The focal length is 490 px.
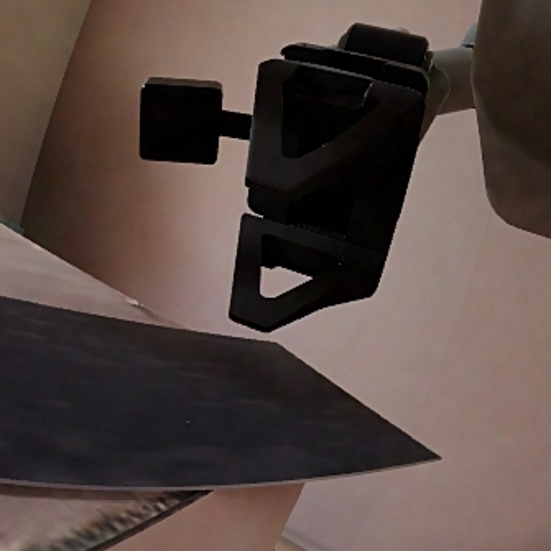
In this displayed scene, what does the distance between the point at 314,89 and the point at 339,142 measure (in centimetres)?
4.4

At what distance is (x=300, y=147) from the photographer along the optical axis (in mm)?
203

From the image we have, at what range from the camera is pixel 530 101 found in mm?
78

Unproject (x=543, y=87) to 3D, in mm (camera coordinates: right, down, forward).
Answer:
(49, -32, 74)

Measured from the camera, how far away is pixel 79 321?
14.9 centimetres

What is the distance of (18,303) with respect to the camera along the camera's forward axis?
0.142m

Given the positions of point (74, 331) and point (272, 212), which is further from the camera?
point (272, 212)

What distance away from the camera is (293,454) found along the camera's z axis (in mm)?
112

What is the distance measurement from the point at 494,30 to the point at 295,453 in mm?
102

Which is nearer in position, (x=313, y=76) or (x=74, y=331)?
(x=74, y=331)

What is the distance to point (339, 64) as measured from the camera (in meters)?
0.196

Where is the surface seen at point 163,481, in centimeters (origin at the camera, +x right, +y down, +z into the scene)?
(-2.0, 3.9, 8.4)

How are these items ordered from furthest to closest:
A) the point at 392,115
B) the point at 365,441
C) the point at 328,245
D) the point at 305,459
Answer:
the point at 328,245
the point at 392,115
the point at 365,441
the point at 305,459

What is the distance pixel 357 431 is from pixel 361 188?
0.102 metres

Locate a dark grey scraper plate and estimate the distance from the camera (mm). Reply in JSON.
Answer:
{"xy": [252, 412], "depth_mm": 130}

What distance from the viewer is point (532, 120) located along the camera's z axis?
8.0 centimetres

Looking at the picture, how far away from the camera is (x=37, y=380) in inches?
3.98

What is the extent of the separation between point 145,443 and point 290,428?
44mm
